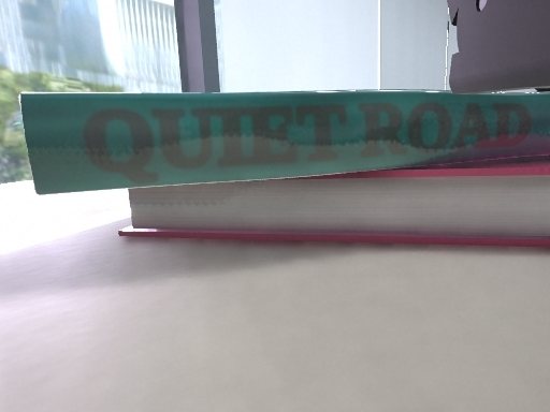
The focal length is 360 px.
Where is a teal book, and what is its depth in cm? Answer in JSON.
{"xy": [121, 148], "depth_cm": 11.0}
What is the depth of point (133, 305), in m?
0.10
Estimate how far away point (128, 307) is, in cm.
10.0
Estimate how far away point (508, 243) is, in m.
0.14
